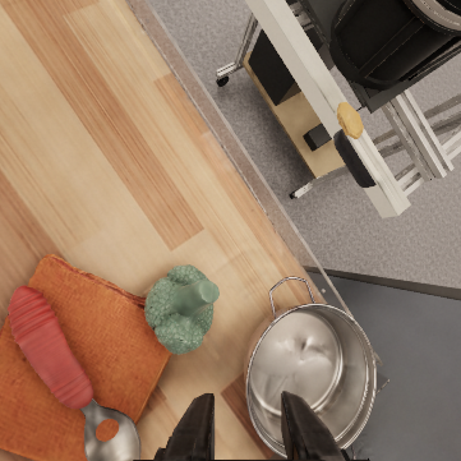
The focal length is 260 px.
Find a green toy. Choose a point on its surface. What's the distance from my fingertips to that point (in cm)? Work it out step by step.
Where the fingertips would meet: pixel (248, 412), depth ~ 14.7 cm
Green toy: pixel (181, 330), depth ~ 15.2 cm
Ahead = object depth - fingertip depth = 15.2 - 14.7 = 0.5 cm
Right of the fingertips ~ -3.9 cm
Down from the fingertips ~ -4.5 cm
Distance = sqrt(ahead**2 + right**2 + down**2) = sqrt(0.5**2 + (-3.9)**2 + (-4.5)**2) = 6.0 cm
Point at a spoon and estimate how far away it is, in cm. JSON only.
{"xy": [32, 316], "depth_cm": 15.1}
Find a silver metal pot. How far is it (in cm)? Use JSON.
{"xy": [309, 344], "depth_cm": 21.2}
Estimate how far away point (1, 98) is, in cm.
17.4
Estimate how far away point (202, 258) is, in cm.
19.8
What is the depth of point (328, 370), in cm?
21.4
